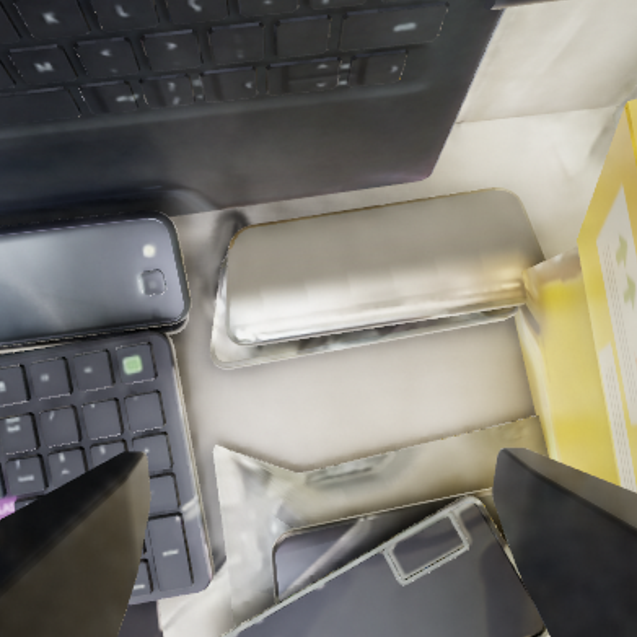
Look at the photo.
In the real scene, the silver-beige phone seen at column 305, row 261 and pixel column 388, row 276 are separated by 3.9 cm, point to point.
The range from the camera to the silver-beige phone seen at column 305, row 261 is 29.3 cm.
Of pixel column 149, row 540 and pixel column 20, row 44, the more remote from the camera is pixel column 149, row 540.
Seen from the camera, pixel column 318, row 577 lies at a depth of 26.9 cm.
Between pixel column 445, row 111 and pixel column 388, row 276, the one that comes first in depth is pixel column 445, row 111.
